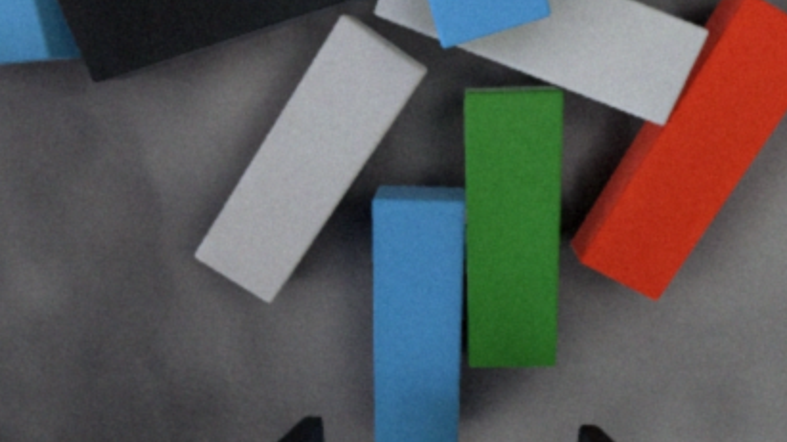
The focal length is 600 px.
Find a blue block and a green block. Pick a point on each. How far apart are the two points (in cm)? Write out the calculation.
Blue block: at (424, 228), depth ≈ 10.6 cm
Green block: at (500, 180), depth ≈ 10.3 cm
Difference across the image ≈ 1.6 cm
Depth difference = 10.6 − 10.3 = 0.3 cm
Total distance = √(difference across the image² + depth difference²) = √(1.6² + 0.3²) = 1.6 cm
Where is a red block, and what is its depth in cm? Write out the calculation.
Position in the image: (713, 138)
Opposite edges: (607, 275), (783, 11)
Size in pixels = √((783 − 607)² + (275 − 11)²) = 317 px
Actual size ≈ 5.1 cm
Depth = focal length × actual size ÷ size in pixels = 600 × 5.1 ÷ 317 = 9.7 cm
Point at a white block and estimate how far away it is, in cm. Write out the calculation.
Position in the image: (313, 129)
Opposite edges: (227, 277), (386, 39)
Size in pixels = √((386 − 227)² + (277 − 39)²) = 286 px
Actual size ≈ 5.1 cm
Depth = focal length × actual size ÷ size in pixels = 600 × 5.1 ÷ 286 = 10.7 cm
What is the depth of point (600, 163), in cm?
11.2
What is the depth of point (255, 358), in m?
0.125
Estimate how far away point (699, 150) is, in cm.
10.0
